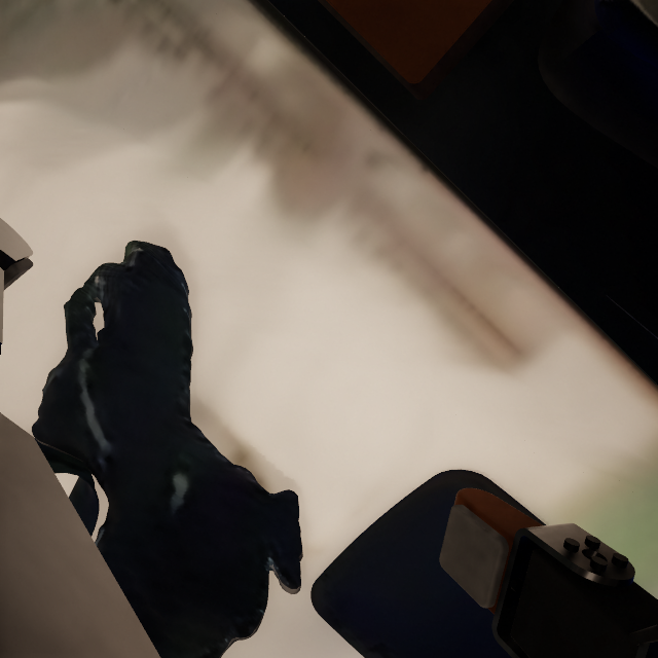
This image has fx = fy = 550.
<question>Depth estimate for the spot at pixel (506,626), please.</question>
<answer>About 0.164 m.</answer>
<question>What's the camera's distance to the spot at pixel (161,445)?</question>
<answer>About 0.269 m.</answer>
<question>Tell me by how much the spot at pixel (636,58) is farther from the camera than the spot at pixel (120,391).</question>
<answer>About 0.252 m.</answer>
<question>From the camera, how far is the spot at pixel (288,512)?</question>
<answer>About 0.279 m.</answer>
